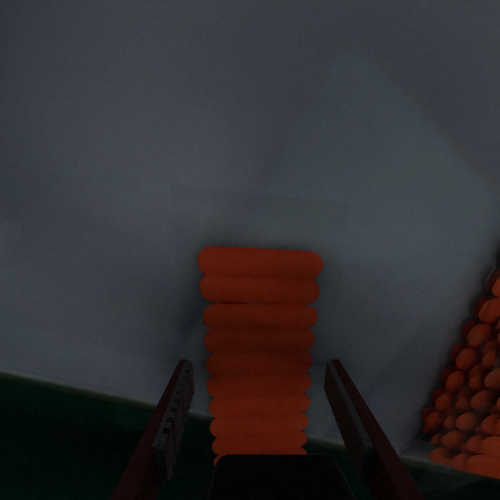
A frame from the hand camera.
move to the surface at (40, 488) in tool frame (metres; use signs: + is right and down and forward) ... (-0.16, 0.11, 0.01)
TCP vertical move in camera frame for the surface at (69, 484) ... down
the surface at (20, 396) offset left or right of the fingertips (metres; use signs: + is right) ... -0.15
